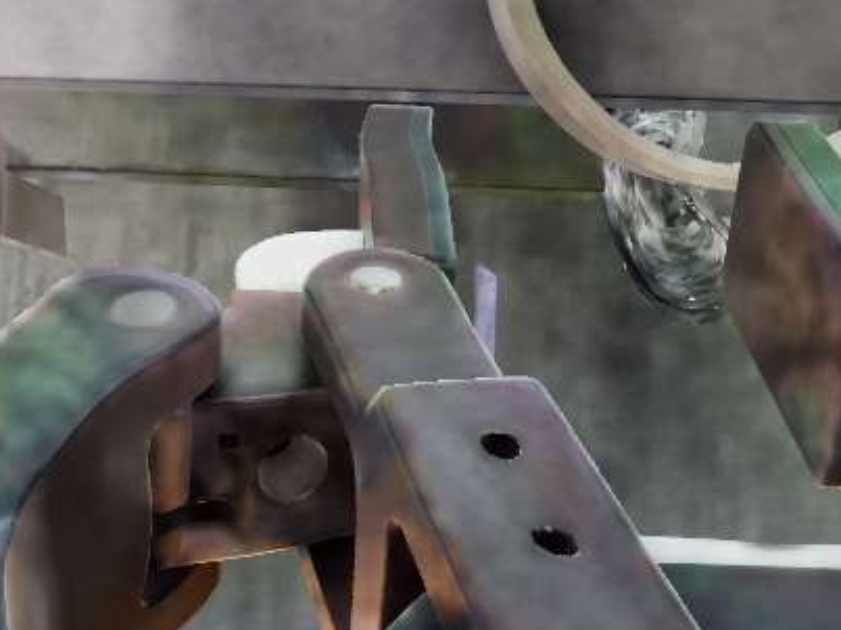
Compute the lateral displacement of the surface at (359,19) from the center of the fingertips.
[1] left by 2.1cm
[2] right by 2.1cm
[1]
How far forward is the surface at (359,19), measured from the fingertips along where the gripper points?
[1] 3.4cm
[2] 2.0cm
[3] 10.6cm
[4] 6.0cm
[3]
